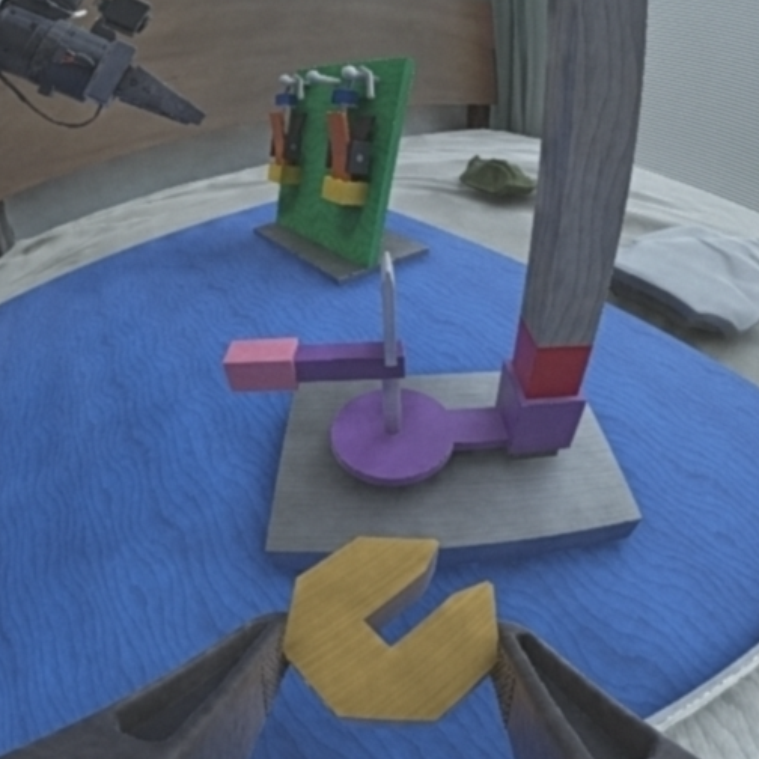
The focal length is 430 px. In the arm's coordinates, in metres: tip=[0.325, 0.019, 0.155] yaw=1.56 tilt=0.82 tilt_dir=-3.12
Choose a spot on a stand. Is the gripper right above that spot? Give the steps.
Stand: pixel (348, 422)
Going straight down, the gripper lands at: (396, 684)
Offset right in the picture ≈ -0.024 m
Offset up in the picture ≈ 0.100 m
Picture right, in the arm's axes = (cos(yaw), sin(yaw)) = (cos(1.56), sin(1.56)) = (0.011, 1.000)
Picture up, in the arm's axes = (-sin(yaw), cos(yaw)) = (-1.000, 0.011)
Move = offset right × picture right + offset up × picture up = -0.024 × (0.011, 1.000) + 0.100 × (-1.000, 0.011) = (-0.100, -0.023) m
Goal = tip + move = (0.325, 0.019) + (-0.100, -0.023) = (0.225, -0.004) m
Distance to move = √((-0.100)² + (-0.023)²) = 0.103 m
Lined up (within 0.02 m)? 0.103 ≥ 0.02, so no
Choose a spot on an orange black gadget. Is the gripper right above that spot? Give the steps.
Orange black gadget: pixel (341, 163)
Going straight down, the gripper lands at: (396, 684)
Offset right in the picture ≈ -0.056 m
Offset up in the picture ≈ 0.319 m
Picture right, in the arm's axes = (cos(yaw), sin(yaw)) = (cos(1.56), sin(1.56)) = (0.011, 1.000)
Picture up, in the arm's axes = (-sin(yaw), cos(yaw)) = (-1.000, 0.011)
Move = offset right × picture right + offset up × picture up = -0.056 × (0.011, 1.000) + 0.319 × (-1.000, 0.011) = (-0.320, -0.052) m
Goal = tip + move = (0.325, 0.019) + (-0.320, -0.052) = (0.005, -0.033) m
Distance to move = √((-0.320)² + (-0.052)²) = 0.324 m
Lined up (within 0.02 m)? 0.324 ≥ 0.02, so no
